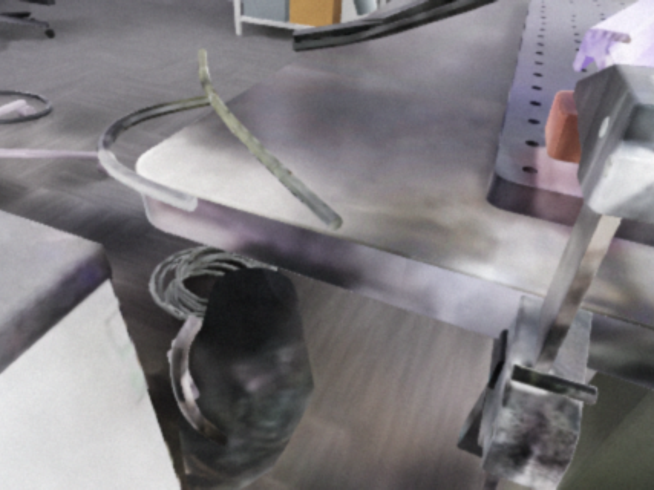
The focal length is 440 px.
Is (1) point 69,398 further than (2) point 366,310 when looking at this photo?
No

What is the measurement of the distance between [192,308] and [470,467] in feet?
2.221

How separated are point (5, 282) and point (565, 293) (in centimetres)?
39.5

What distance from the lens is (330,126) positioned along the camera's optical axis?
0.726ft

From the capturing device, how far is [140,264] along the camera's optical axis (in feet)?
3.912

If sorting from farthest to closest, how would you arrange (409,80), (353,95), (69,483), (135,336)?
(135,336) → (69,483) → (409,80) → (353,95)

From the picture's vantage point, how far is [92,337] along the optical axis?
1.359 ft

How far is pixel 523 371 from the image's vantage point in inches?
4.62

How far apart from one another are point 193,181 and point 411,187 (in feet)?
0.285

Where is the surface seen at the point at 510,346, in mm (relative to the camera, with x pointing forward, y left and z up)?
(134, -55, -31)

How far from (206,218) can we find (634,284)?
0.491 ft

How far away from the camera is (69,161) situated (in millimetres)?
1595

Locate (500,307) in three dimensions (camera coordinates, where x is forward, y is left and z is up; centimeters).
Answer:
(14.4, -5.6, -2.0)

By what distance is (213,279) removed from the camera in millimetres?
1163

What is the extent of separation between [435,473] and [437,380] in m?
0.202

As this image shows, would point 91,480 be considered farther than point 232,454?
No

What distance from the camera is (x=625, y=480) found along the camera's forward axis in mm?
288

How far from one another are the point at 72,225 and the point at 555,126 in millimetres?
1427

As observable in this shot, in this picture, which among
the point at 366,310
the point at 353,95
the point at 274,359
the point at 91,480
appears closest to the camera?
the point at 353,95

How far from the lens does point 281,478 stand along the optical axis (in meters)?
0.782

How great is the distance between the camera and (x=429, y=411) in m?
0.903

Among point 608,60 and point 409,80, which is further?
point 409,80

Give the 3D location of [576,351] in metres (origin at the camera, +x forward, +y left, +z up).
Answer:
(0.128, -0.071, -0.030)
